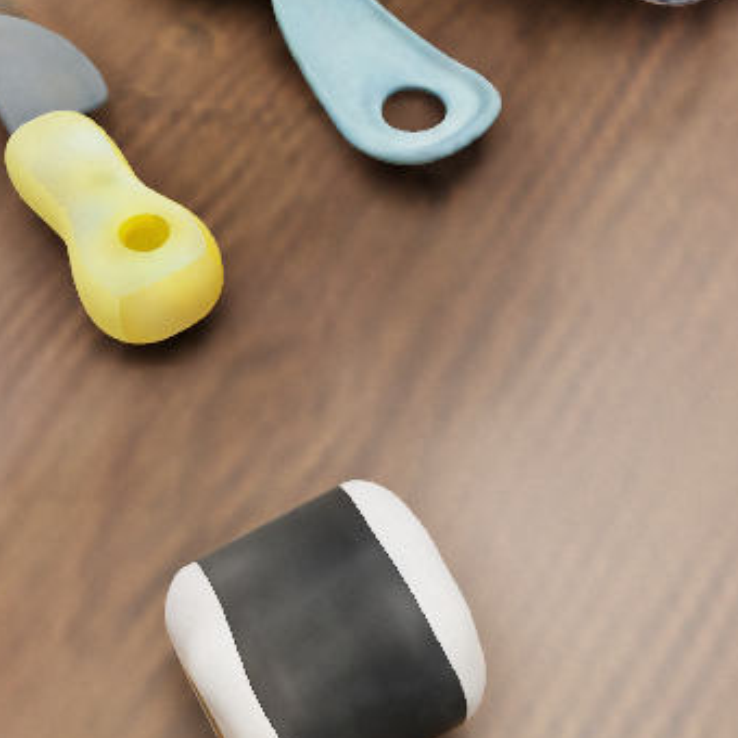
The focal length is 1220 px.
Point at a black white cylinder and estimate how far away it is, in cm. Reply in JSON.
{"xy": [331, 660], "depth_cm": 15.2}
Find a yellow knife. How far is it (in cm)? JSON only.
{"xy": [87, 185], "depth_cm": 20.0}
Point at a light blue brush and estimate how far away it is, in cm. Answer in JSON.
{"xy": [311, 11], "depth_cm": 23.5}
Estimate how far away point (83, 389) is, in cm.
20.0
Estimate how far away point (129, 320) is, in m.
0.192
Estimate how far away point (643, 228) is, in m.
0.226
